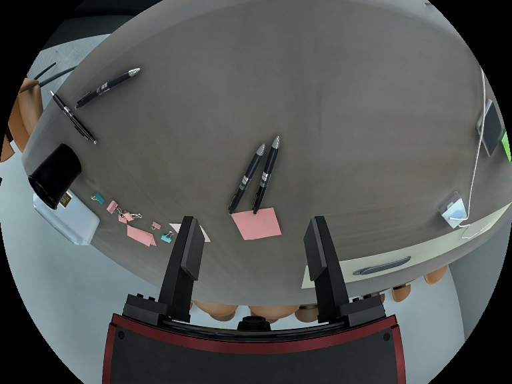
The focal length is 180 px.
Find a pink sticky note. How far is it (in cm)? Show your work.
Pixel: (250, 223)
Edge pixels: (238, 227), (277, 220)
Apparent size = √((277 - 238)² + (227 - 220)²) = 40 px
Actual size ≈ 7.3 cm
Distance = focal length · actual size / apparent size = 180 · 7.3 / 40 = 32.9 cm
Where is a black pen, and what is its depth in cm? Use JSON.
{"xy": [254, 163], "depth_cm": 21.1}
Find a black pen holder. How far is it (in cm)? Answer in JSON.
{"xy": [56, 177], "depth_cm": 16.4}
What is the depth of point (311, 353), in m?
0.050
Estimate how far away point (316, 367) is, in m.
0.045
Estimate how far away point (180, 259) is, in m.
0.092
